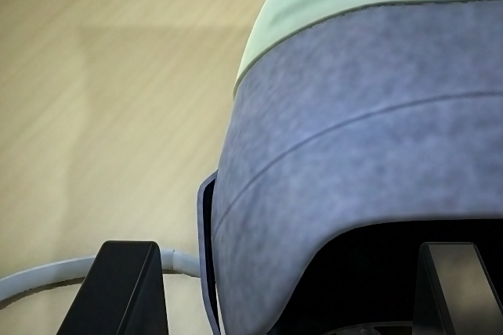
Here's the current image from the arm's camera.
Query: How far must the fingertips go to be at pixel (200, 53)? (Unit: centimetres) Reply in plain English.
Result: Measured at the fingertips, my distance to pixel (200, 53) is 11.6 cm.
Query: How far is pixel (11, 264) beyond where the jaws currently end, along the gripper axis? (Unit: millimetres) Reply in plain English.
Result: The gripper's remaining advance to be level with pixel (11, 264) is 52 mm.
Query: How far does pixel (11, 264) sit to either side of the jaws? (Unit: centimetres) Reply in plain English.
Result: Lining my fingers up with pixel (11, 264) takes a sideways move of 6.5 cm left.
